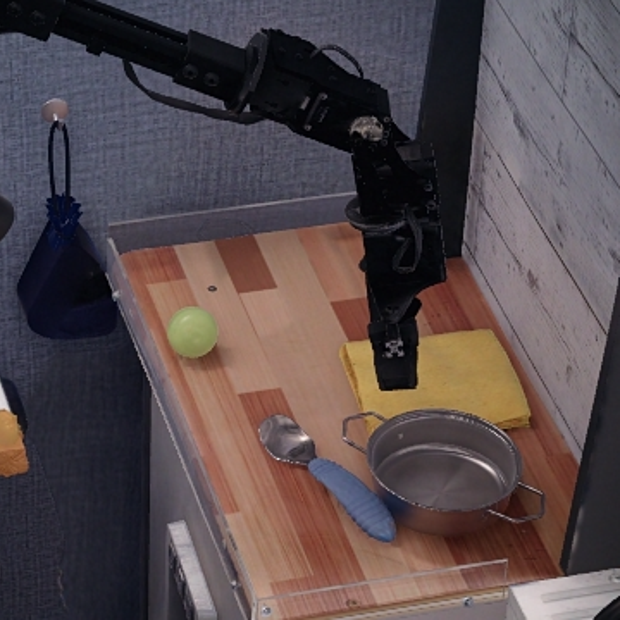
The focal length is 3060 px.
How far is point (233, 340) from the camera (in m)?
2.106
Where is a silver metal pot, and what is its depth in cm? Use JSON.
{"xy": [431, 467], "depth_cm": 199.8}
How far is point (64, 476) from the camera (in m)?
2.325
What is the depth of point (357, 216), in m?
1.807
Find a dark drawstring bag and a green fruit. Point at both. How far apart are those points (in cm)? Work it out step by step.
Dark drawstring bag: pixel (74, 291), depth ≈ 218.4 cm
Green fruit: pixel (190, 340), depth ≈ 207.2 cm
Gap in the image plane ≈ 8.5 cm
Depth gap = 218.4 − 207.2 = 11.2 cm
Total distance = √(gap in the image plane² + depth gap²) = √(8.5² + 11.2²) = 14.1 cm
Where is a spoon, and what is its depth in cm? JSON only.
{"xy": [285, 448], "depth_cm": 201.2}
